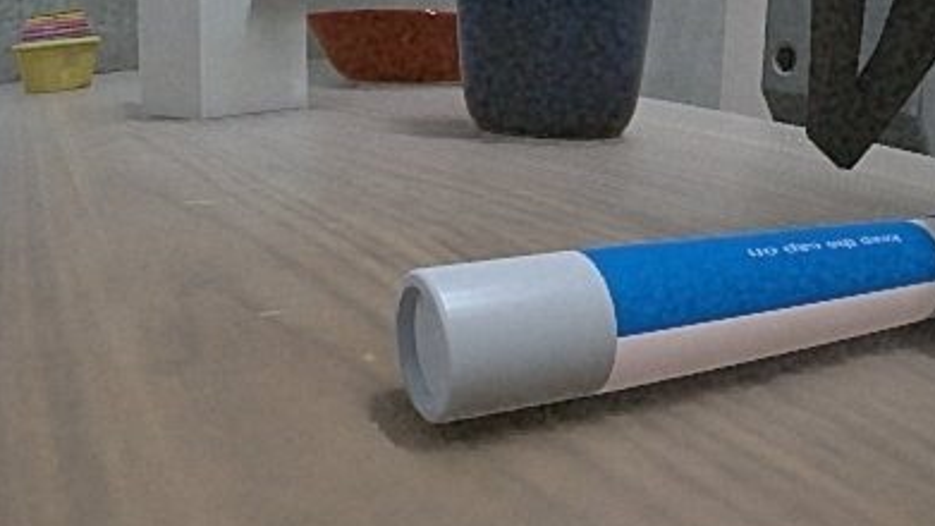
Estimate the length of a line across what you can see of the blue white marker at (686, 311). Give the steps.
Real size ~ 1.6 cm
Edges: (677, 239), (694, 372)
Size in pixels = sqrt((694 - 677)**2 + (372 - 239)**2) = 134 px
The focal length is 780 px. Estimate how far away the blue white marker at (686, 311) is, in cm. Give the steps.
Distance = focal length * real size / size in pixels = 780 * 1.6 / 134 = 9.3 cm
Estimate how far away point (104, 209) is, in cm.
17.9
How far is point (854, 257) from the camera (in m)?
0.097
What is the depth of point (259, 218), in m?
0.169
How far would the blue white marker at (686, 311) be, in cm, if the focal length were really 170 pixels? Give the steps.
Distance = focal length * real size / size in pixels = 170 * 1.6 / 134 = 2.0 cm
